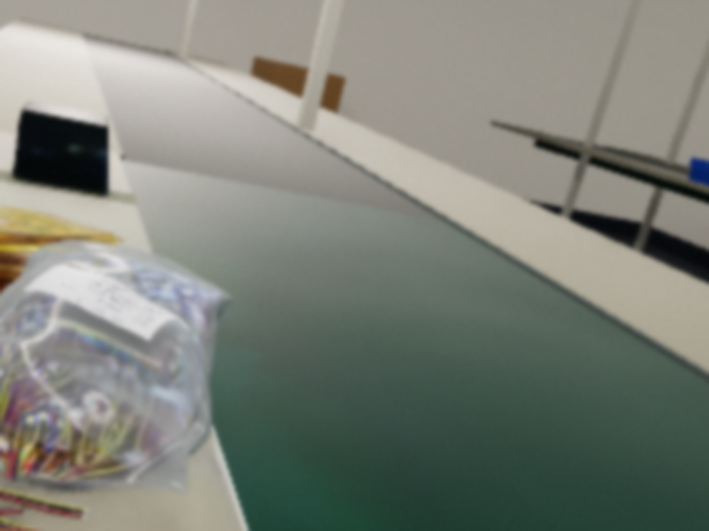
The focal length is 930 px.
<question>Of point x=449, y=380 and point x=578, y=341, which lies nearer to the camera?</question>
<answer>Point x=449, y=380.</answer>
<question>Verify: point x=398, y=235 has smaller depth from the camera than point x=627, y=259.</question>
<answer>Yes.</answer>
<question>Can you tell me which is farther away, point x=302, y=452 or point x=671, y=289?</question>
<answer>Point x=671, y=289.</answer>
